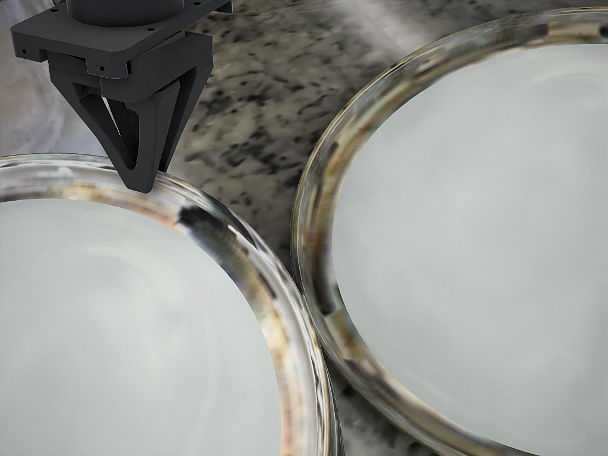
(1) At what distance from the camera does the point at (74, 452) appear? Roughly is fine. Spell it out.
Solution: forty-six centimetres
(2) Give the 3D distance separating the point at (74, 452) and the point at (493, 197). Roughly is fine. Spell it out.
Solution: twenty-eight centimetres
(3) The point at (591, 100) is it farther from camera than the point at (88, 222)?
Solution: yep
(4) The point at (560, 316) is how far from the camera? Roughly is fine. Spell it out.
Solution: fifty-two centimetres
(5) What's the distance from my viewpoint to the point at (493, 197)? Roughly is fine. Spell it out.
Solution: fifty-eight centimetres
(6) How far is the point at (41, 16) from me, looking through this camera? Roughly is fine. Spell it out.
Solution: forty-seven centimetres
